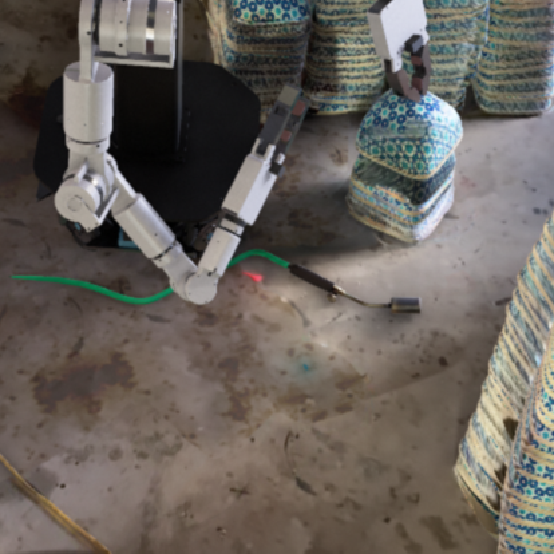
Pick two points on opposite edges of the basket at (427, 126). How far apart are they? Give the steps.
True size: about 22.1 cm
Edges: (369, 110), (452, 151)
Apparent size = sqrt((452 - 369)^2 + (151 - 110)^2) = 93 px
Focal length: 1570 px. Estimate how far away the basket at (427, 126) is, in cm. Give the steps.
Distance = focal length * true size / apparent size = 1570 * 22.1 / 93 = 373.1 cm
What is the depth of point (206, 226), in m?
3.759
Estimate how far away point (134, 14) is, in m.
2.881
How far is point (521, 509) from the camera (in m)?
2.906
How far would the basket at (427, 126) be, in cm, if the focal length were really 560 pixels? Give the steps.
Distance = focal length * true size / apparent size = 560 * 22.1 / 93 = 133.1 cm
